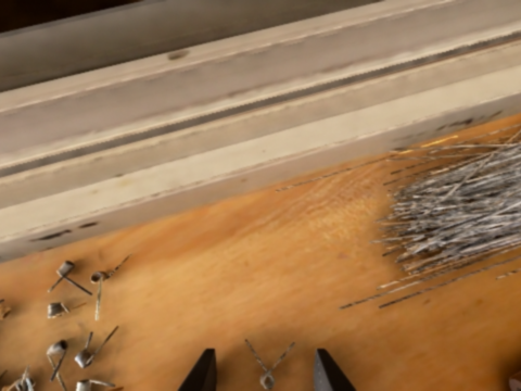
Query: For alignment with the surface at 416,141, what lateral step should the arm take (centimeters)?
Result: 6.6 centimeters to the right, approximately.
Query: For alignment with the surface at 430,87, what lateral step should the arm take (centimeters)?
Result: 7.7 centimeters to the right, approximately.
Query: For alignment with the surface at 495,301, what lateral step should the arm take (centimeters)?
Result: 8.6 centimeters to the right, approximately.
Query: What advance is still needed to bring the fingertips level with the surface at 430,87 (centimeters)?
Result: About 6.9 centimeters.
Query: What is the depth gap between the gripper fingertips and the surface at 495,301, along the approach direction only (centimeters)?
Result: Roughly 1.5 centimeters ahead of the tips.
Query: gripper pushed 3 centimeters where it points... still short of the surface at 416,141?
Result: Yes.
